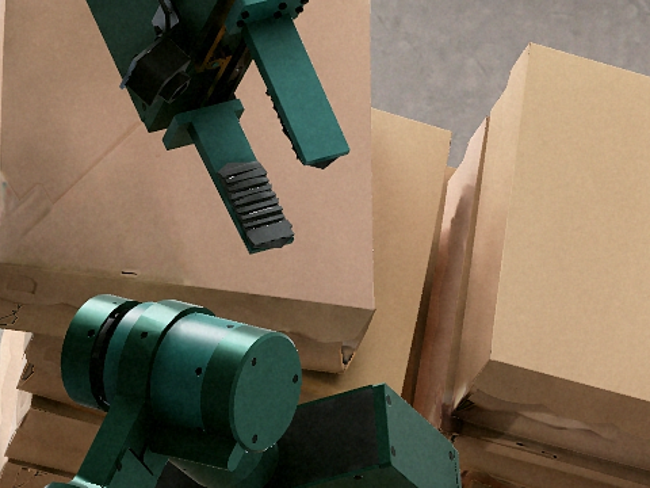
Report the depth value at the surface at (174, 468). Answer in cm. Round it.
approximately 169 cm
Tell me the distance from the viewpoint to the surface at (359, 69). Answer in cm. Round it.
approximately 193 cm
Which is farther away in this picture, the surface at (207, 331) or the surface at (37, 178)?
the surface at (37, 178)
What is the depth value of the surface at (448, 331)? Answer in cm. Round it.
approximately 197 cm
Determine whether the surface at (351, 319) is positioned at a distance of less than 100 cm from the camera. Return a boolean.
false
